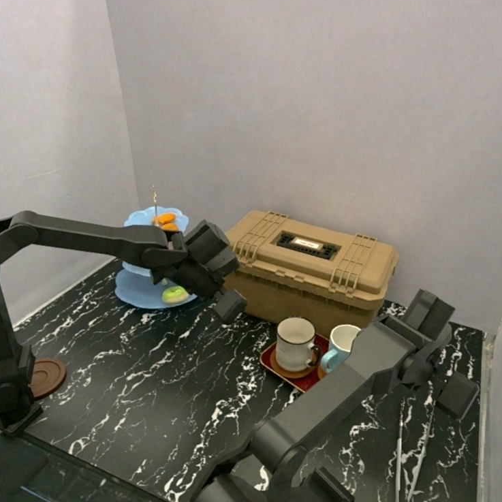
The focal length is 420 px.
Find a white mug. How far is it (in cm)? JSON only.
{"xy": [299, 350], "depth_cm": 92.1}
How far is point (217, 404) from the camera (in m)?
0.889
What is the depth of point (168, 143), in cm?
126.2
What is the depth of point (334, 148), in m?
1.092
